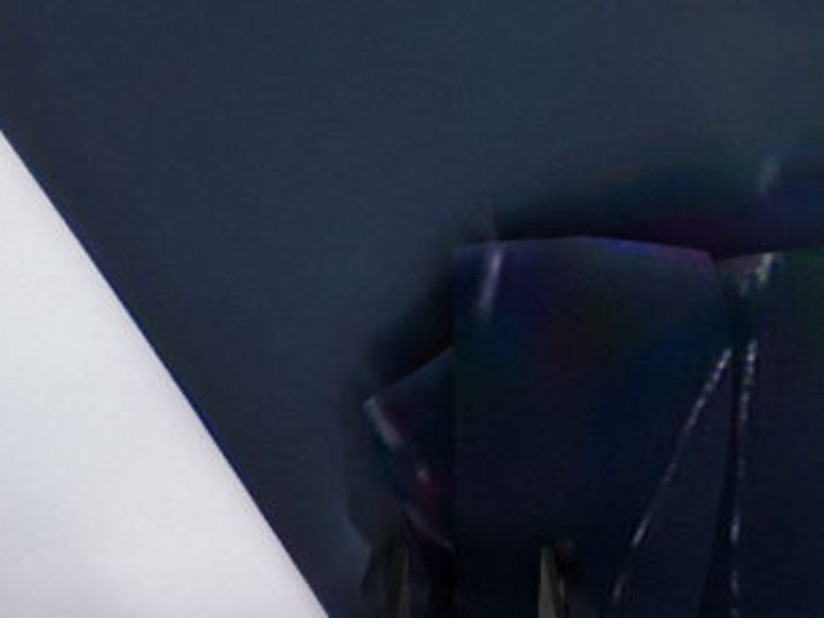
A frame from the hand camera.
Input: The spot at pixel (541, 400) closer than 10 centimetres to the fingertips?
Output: yes
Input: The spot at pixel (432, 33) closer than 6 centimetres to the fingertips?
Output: no
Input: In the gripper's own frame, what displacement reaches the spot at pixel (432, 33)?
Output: left by 0.9 centimetres / up by 11.8 centimetres / forward by 2.7 centimetres
